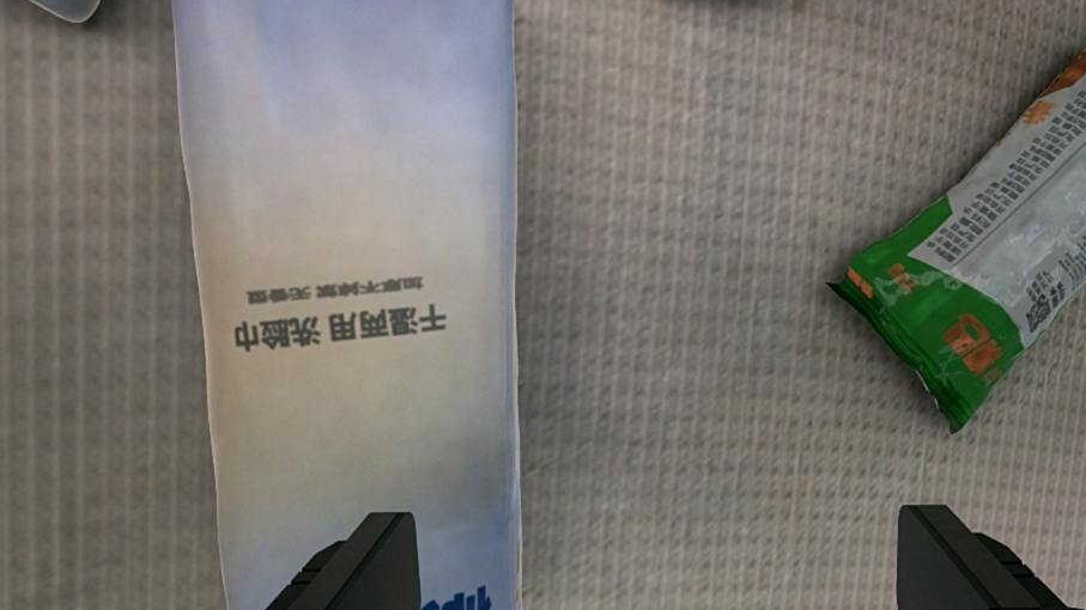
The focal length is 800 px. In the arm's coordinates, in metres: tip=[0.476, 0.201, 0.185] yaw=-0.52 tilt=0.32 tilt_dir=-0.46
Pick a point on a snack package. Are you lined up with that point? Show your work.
Snack package: at (996, 296)
Where the gripper would land: (503, 360)
Error right in the picture: about 0.209 m
Error up in the picture: about 0.017 m
Picture right, in the arm's axes = (cos(yaw), sin(yaw)) = (cos(-0.52), sin(-0.52)) = (0.868, -0.497)
Picture up, in the arm's axes = (-sin(yaw), cos(yaw)) = (0.497, 0.868)
Move = error right * picture right + error up * picture up = 0.209 * (0.868, -0.497) + 0.017 * (0.497, 0.868) = (0.190, -0.089) m
Goal = tip + move = (0.476, 0.201) + (0.190, -0.089) = (0.666, 0.112) m
Distance to move = sqrt(0.190^2 + (-0.089)^2) = 0.210 m
Lined up (within 0.02 m)? 0.210 >= 0.02, so no
